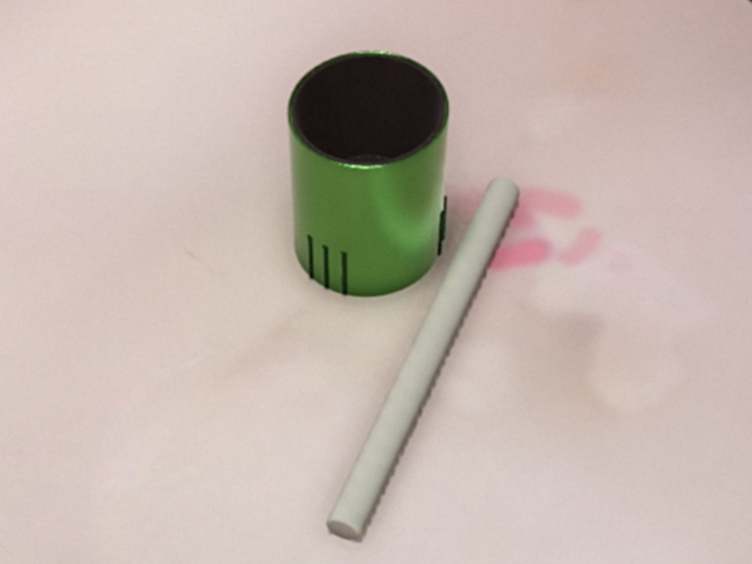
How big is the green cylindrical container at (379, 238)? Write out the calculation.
Real span ≈ 5.6 cm
Edge pixels: (367, 50), (367, 296)
Span in pixels = 296 − 50 = 246 px
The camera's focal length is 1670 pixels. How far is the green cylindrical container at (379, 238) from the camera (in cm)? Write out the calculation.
Depth = focal length × real span / span in pixels = 1670 × 5.6 / 246 = 38.0 cm
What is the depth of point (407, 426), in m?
0.369
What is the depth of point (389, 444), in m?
0.365
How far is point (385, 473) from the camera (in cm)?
36.4
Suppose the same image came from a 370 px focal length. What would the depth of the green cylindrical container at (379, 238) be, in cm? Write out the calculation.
Depth = focal length × real span / span in pixels = 370 × 5.6 / 246 = 8.4 cm
